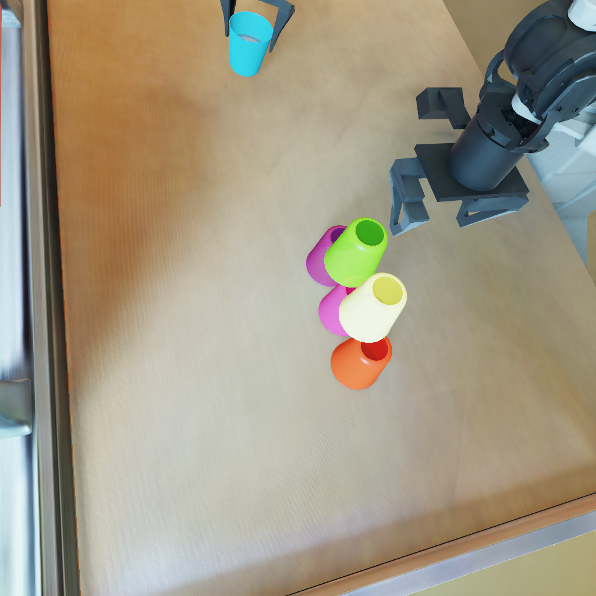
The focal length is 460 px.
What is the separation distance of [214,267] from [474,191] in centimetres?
41.3

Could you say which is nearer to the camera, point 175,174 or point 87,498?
point 87,498

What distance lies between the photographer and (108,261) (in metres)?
0.682

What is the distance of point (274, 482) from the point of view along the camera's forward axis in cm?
59.9

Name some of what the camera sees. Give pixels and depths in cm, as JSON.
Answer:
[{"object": "blue plastic cup", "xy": [247, 31], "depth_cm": 83.3}, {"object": "red plastic cup", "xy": [349, 361], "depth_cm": 63.0}, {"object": "green plastic cup", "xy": [351, 265], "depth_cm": 60.8}, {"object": "yellow plastic cup", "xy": [361, 307], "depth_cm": 56.8}]

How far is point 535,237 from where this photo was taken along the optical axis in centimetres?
88.0

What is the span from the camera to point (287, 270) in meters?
0.738

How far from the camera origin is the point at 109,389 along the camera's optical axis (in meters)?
0.607

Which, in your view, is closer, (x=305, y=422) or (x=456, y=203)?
(x=305, y=422)

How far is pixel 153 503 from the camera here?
56.1 cm

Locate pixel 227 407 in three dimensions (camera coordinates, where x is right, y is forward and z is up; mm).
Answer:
(-96, 628, -150)

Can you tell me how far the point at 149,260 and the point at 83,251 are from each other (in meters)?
0.095

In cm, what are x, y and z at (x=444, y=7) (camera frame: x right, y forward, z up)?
(36.9, 115.1, 73.1)

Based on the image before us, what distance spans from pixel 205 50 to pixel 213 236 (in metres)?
0.436

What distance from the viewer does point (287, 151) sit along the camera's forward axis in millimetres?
845

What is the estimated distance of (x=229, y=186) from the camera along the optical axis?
785 millimetres

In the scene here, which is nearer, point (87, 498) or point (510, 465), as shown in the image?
point (87, 498)

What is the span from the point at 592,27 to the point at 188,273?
557 millimetres
